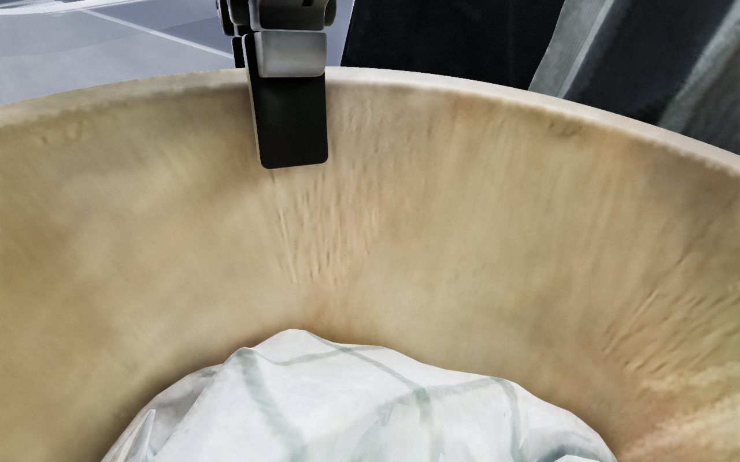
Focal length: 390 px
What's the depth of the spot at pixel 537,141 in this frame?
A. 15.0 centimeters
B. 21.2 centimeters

A

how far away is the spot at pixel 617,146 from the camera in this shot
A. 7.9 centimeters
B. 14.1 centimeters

B

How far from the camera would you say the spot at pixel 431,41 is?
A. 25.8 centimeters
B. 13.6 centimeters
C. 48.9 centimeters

C

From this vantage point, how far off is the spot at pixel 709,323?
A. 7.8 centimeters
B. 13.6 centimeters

B

